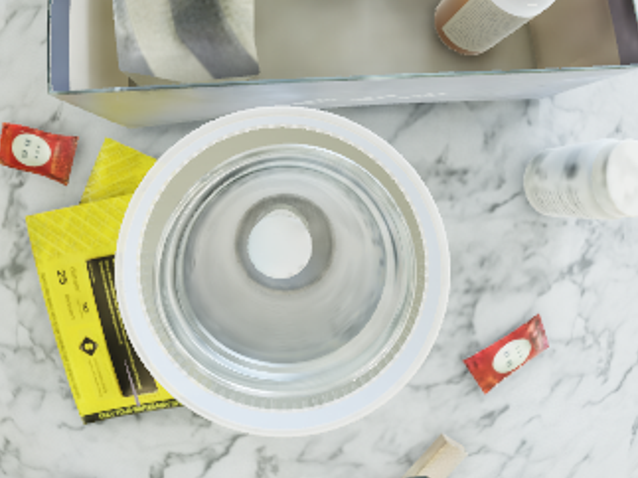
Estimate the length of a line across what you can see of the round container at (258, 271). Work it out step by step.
Physical size ~ 10.0 cm
Opposite edges: (152, 271), (416, 271)
Size in pixels = 416 - 152 = 264 px
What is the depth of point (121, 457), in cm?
29.6
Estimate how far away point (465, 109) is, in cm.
30.4
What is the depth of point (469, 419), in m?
0.318
